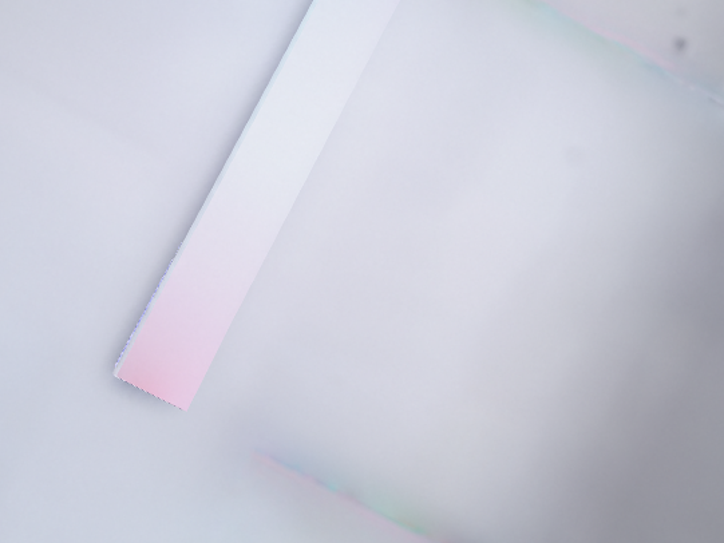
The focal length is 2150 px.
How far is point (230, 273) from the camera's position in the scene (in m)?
1.011

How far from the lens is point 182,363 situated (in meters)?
1.007

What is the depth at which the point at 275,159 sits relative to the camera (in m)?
1.012

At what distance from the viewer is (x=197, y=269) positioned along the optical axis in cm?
100.3

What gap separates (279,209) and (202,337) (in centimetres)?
7.1

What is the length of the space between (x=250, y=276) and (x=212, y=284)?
0.020m

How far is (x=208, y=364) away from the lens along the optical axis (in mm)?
1012

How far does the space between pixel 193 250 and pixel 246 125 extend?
0.211ft

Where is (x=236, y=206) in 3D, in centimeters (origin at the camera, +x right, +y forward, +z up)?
(-5.9, 100.7, 3.0)

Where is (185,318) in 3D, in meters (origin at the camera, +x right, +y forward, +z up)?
(-0.083, 1.004, -0.022)

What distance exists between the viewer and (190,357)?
3.307ft

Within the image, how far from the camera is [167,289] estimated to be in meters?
0.998

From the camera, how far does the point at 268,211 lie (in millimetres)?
1014
